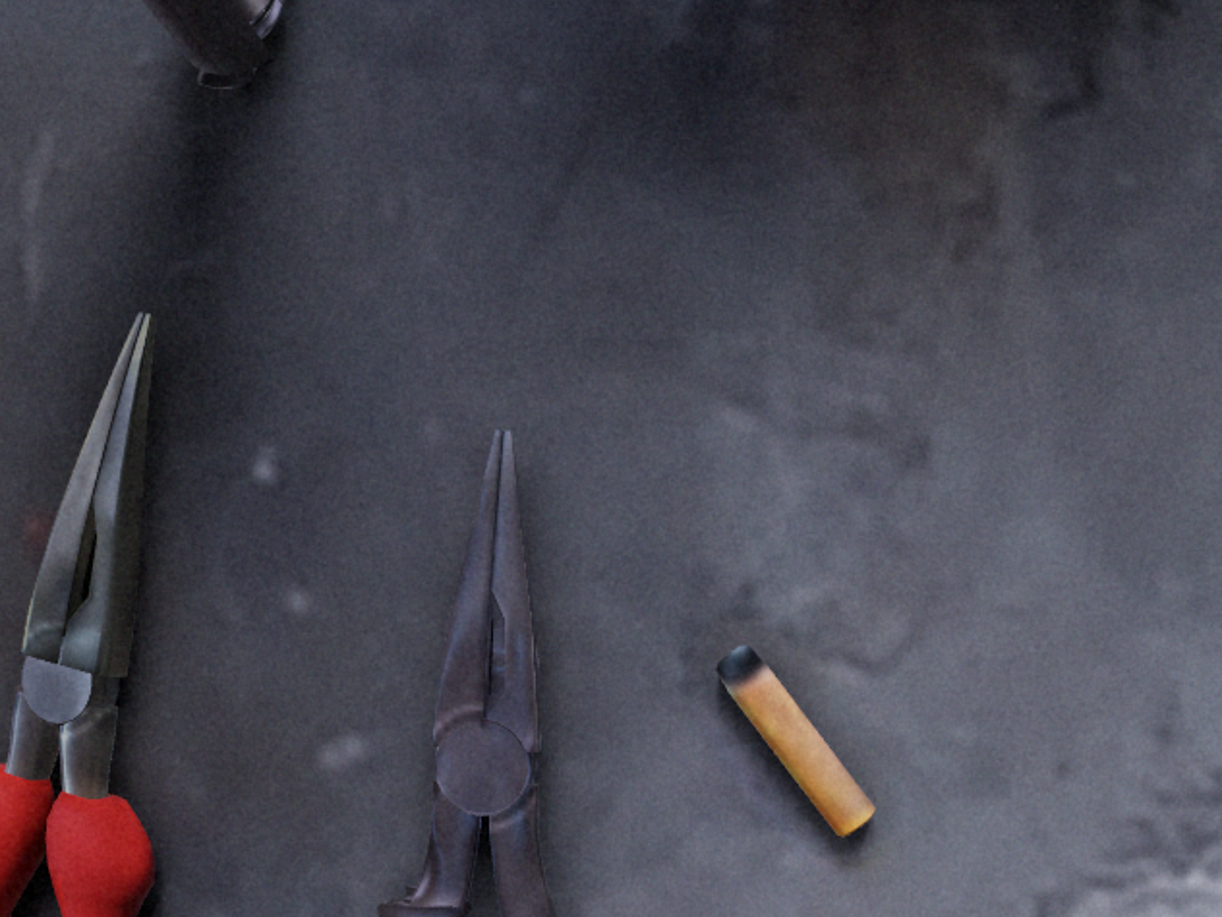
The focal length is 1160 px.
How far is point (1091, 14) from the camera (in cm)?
22.1
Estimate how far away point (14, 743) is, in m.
0.180
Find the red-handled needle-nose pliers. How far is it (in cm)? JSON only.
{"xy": [466, 770], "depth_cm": 18.5}
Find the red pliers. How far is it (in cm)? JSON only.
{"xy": [28, 827], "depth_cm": 17.7}
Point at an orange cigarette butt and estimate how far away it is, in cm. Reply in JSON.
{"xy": [845, 792], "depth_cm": 18.8}
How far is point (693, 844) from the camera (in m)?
0.193
